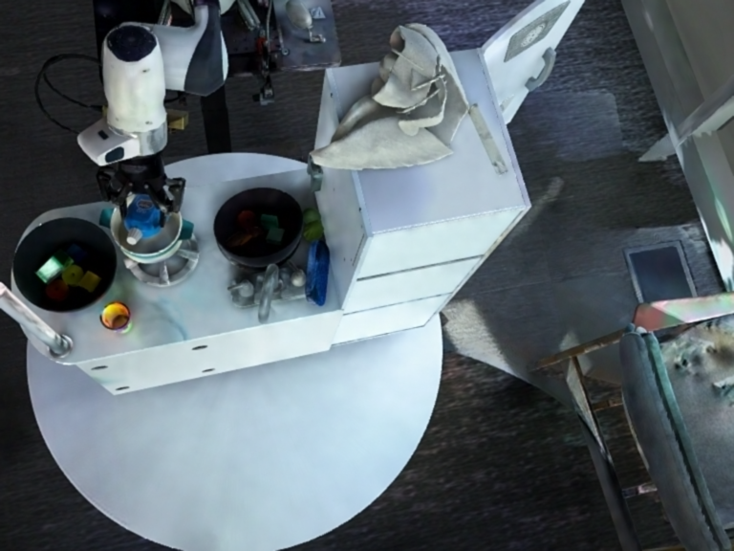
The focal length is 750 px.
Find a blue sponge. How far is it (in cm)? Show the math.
Location: (315, 293)
Endpoints: (313, 305), (321, 240)
Size in the image = √((321 - 313)² + (305 - 240)²) = 65 px
Physical size ≈ 12.3 cm
Depth = focal length · physical size / size in the image = 750 · 12.3 / 65 = 141.9 cm
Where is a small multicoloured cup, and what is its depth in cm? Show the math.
Location: (121, 322)
Endpoints: (101, 310), (131, 322)
Size in the image = √((131 - 101)² + (322 - 310)²) = 32 px
Physical size ≈ 5.8 cm
Depth = focal length · physical size / size in the image = 750 · 5.8 / 32 = 135.9 cm
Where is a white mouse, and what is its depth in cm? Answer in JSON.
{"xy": [299, 16], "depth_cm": 192.3}
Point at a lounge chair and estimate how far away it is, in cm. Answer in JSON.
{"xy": [686, 363], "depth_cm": 228.7}
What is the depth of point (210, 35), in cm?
114.8
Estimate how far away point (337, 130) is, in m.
1.11
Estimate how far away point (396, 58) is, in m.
1.11
